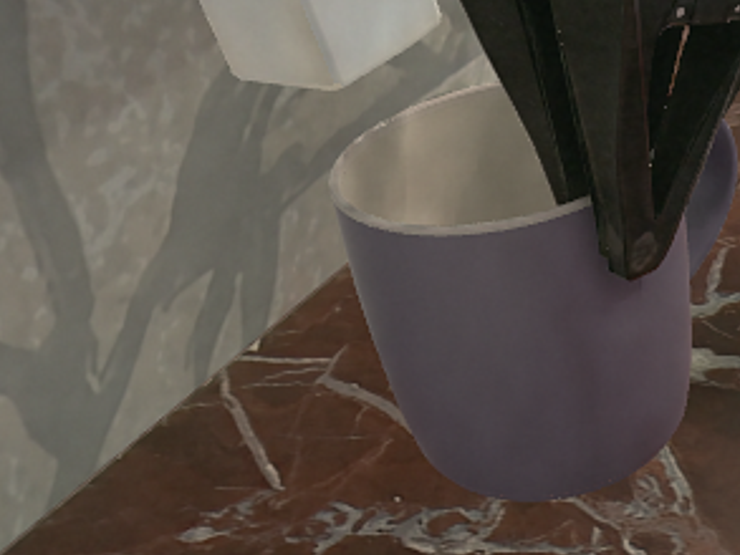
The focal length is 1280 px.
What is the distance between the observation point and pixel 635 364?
31.0 centimetres

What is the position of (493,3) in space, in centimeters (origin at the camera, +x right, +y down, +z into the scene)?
(2.6, -5.8, 27.0)

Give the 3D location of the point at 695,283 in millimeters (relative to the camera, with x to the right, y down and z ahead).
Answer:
(128, 2, 493)

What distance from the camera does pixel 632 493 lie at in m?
0.416

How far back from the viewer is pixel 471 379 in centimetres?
30.8

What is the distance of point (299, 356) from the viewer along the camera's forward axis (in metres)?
0.531

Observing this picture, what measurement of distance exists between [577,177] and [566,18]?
0.134 ft

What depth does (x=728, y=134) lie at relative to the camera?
1.176 feet

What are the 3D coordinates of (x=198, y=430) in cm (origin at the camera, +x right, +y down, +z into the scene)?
(-6.7, 6.0, 51.2)

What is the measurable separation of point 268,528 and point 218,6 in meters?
0.271

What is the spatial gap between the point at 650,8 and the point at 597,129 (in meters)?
0.030

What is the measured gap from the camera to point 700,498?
15.96 inches

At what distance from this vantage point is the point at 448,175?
1.199 ft

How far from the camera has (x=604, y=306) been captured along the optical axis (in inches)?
11.71

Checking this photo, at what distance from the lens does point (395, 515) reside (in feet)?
1.446
